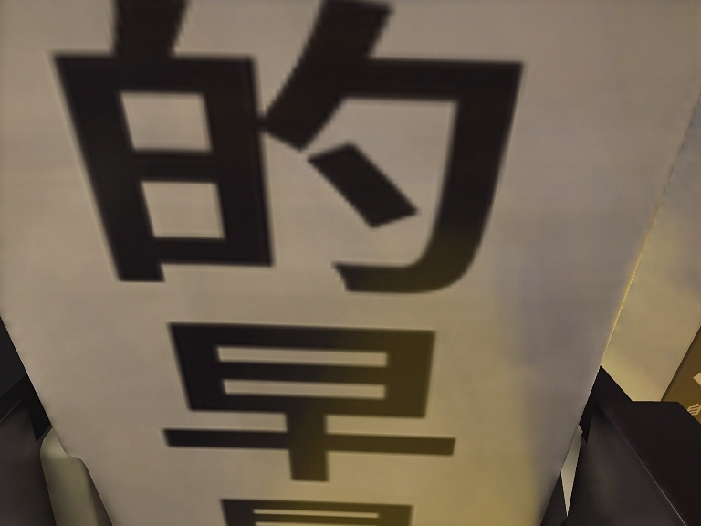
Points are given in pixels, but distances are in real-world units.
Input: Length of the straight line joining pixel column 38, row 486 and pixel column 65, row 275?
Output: 19 millimeters.
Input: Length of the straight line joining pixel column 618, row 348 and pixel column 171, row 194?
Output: 235 millimeters.
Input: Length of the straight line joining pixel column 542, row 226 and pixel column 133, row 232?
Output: 21 millimeters.
